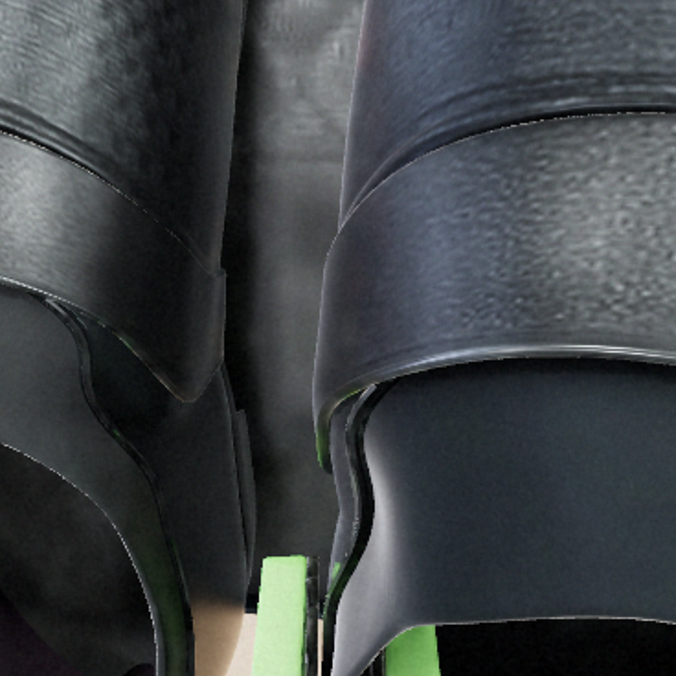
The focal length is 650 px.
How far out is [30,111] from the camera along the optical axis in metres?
0.09

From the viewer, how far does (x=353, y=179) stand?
0.244 ft

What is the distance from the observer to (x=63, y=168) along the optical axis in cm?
9.2

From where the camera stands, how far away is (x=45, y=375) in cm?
8.8

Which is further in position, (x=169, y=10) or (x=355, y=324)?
(x=169, y=10)

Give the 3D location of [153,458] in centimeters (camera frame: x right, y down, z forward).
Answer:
(-3.0, 2.0, 10.5)

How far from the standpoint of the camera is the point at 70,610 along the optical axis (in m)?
0.17

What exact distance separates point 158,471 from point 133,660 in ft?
0.32

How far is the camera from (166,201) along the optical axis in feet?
0.35

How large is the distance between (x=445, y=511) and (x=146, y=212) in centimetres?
7.1

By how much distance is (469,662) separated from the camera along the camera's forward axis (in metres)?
0.14

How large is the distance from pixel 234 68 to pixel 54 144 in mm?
56

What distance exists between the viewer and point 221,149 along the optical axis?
5.09 inches

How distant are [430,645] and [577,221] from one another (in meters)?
0.06

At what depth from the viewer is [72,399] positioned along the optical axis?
3.66 inches

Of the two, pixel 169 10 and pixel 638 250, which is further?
pixel 169 10

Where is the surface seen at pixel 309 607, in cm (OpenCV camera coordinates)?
(-0.4, 3.9, 8.9)

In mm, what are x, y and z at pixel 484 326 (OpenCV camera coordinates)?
(11, -1, 50)

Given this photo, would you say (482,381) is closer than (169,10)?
Yes
